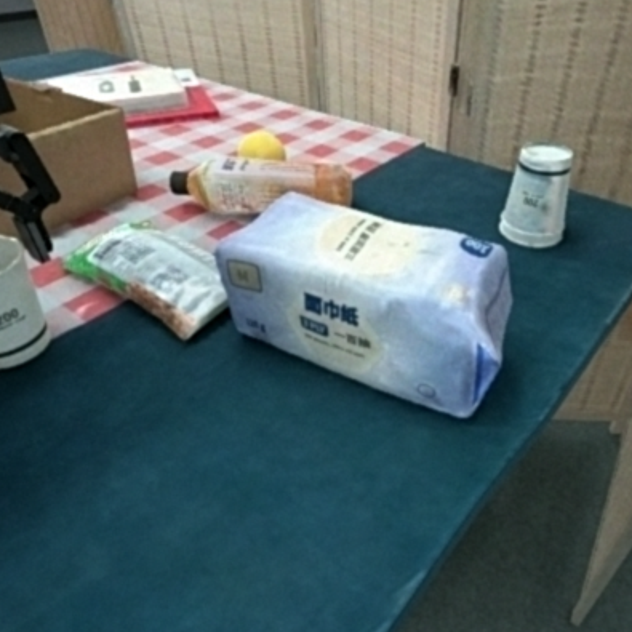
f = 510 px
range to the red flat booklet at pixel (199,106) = 92 cm
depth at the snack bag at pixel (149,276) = 49 cm
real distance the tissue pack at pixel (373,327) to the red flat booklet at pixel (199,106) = 71 cm
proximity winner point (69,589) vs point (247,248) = Point (69,589)
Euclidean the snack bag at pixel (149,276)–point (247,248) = 14 cm
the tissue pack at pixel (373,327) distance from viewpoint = 36 cm
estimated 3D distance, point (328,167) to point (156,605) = 45 cm
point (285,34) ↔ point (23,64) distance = 59 cm
